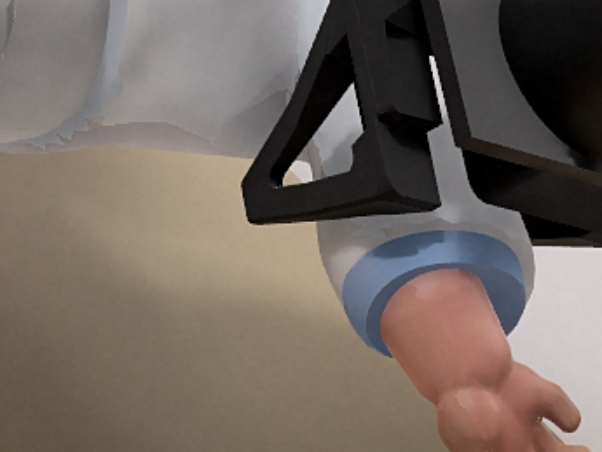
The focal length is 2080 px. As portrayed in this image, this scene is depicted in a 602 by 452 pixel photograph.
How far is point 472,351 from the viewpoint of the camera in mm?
564

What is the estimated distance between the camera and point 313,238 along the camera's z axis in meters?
1.04

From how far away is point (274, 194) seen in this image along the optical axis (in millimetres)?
614

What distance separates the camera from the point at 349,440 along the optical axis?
0.87 meters

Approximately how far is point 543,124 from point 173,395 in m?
0.29

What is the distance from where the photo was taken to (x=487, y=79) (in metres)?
0.56

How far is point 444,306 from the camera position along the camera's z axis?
0.56 meters

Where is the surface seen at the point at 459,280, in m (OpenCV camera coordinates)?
(0.042, 0.015, 0.568)

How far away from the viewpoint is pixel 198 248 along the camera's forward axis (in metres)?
0.95

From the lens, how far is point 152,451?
76.7 cm

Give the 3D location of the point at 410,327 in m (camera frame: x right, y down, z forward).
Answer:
(0.029, 0.027, 0.564)

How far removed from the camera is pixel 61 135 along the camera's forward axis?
588 millimetres

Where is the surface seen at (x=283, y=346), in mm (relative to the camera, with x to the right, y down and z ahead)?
(-8, 53, 912)
